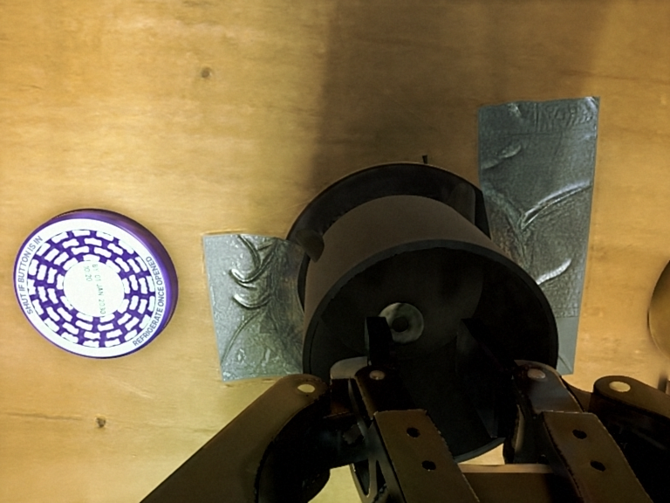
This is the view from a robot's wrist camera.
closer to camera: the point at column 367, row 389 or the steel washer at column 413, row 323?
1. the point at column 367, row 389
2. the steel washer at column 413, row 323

1

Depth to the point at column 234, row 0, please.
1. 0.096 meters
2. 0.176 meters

2

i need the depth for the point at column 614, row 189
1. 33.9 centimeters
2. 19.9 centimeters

2

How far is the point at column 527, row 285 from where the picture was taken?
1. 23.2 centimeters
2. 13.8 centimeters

2

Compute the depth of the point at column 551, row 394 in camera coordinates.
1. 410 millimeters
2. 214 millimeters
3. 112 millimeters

3

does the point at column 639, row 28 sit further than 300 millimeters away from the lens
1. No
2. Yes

1

